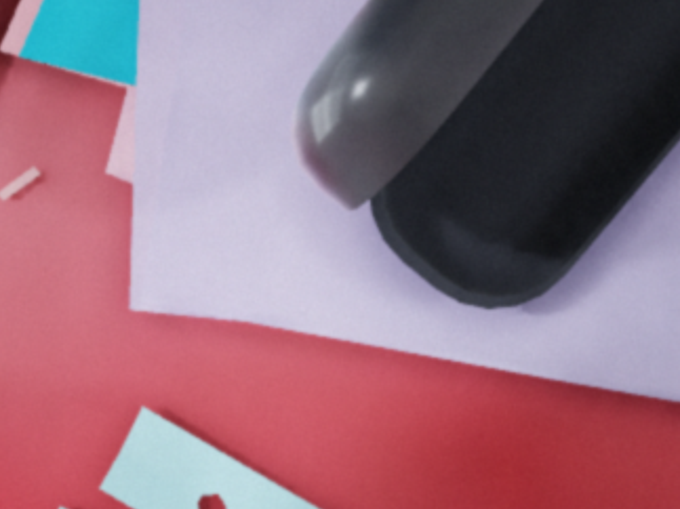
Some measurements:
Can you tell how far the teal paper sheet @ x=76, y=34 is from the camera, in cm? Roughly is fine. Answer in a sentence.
The estimated depth of the teal paper sheet @ x=76, y=34 from the camera is 18 centimeters.
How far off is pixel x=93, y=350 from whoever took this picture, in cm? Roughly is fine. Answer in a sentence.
Seen from the camera, pixel x=93, y=350 lies at a depth of 17 centimeters.
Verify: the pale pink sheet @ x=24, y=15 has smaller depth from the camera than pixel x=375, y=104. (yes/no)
No.
